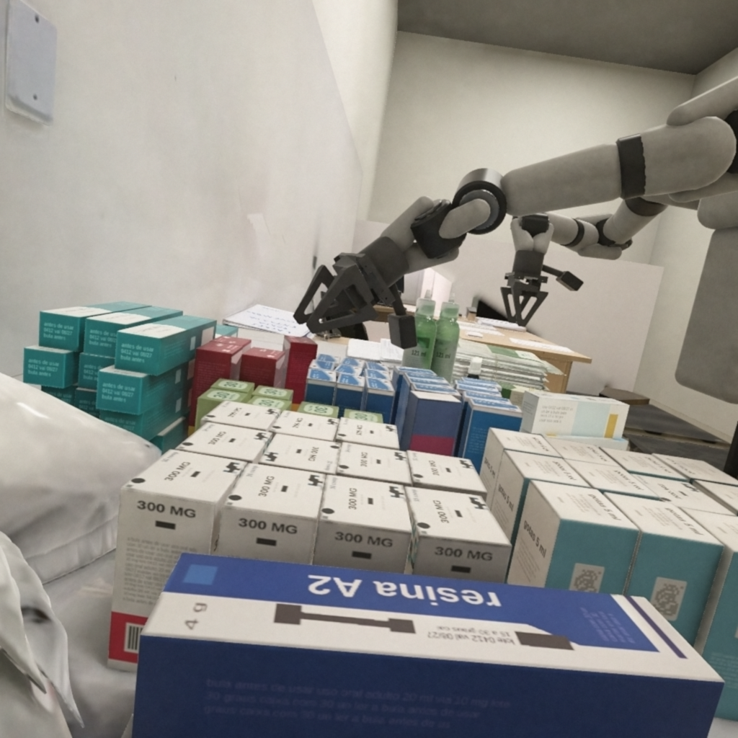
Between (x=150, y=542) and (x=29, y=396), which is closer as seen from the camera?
(x=150, y=542)

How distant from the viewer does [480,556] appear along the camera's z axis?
0.738 feet

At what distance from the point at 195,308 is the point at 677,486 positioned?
1.138 metres

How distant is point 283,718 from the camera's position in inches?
6.39

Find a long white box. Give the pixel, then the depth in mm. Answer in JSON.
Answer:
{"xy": [592, 416], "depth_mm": 674}

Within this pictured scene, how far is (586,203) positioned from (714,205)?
0.447 m

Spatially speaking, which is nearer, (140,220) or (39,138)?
(39,138)

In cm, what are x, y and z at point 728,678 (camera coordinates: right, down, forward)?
(18.2, 15.7, 26.2)

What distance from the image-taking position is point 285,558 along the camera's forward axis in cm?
22.5

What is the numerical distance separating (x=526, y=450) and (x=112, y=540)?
280 mm

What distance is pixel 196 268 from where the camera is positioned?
4.027 feet

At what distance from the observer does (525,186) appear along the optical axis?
575mm

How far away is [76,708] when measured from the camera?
18.1 centimetres

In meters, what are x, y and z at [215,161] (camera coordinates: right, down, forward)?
(-0.367, -0.497, 1.241)

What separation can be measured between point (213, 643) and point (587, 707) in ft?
0.403

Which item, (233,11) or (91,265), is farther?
(233,11)

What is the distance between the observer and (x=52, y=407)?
30.3cm

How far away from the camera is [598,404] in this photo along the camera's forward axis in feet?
2.207
